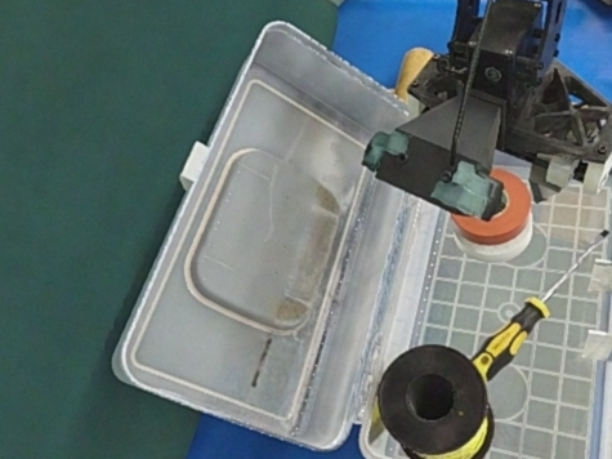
Operator: How much is the distance from the surface at (540, 56) to the white tape roll seen at (512, 248)? Round it.
Robot: 24 cm
Operator: How much is the distance from the surface at (143, 75) to the surface at (445, 107)? Round it.
Robot: 28 cm
Operator: How much is the distance from the surface at (211, 250) to the surface at (378, 194)? Round it.
Robot: 18 cm
Operator: How much is the distance from the surface at (214, 99) to the surface at (47, 181)? Round it.
Robot: 22 cm
Operator: Along the camera's optical axis, how much farther is the white tape roll seen at (512, 248) than the surface at (540, 56)? Round it.
Robot: 21 cm
